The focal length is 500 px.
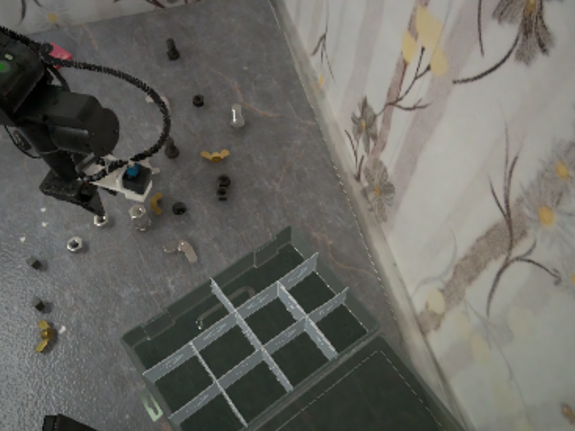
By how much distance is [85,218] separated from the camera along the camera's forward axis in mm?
814

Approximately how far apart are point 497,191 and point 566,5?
0.191 meters

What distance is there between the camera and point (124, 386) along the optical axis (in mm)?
680

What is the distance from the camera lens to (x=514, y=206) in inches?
20.18

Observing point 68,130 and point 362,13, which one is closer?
point 68,130

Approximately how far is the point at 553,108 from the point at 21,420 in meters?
0.716

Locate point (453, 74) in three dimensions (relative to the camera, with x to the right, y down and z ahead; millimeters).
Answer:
(179, -153, 566)

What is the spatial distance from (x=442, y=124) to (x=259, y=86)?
0.455 metres

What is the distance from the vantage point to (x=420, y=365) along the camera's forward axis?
729 mm

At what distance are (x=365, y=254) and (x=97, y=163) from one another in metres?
0.420

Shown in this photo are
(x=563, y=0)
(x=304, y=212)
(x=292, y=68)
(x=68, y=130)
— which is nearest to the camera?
(x=563, y=0)

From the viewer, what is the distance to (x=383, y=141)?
78.0 centimetres

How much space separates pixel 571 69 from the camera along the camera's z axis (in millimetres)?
407

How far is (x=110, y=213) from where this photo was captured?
0.820m

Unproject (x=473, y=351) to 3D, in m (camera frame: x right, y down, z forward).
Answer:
(0.228, 0.168, 0.643)

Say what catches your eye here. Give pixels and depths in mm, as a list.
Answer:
- divider plates (157, 372): 658 mm
- silver wing nut (184, 246): 773 mm

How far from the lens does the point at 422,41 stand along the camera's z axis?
2.016 ft

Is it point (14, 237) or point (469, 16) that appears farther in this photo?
point (14, 237)
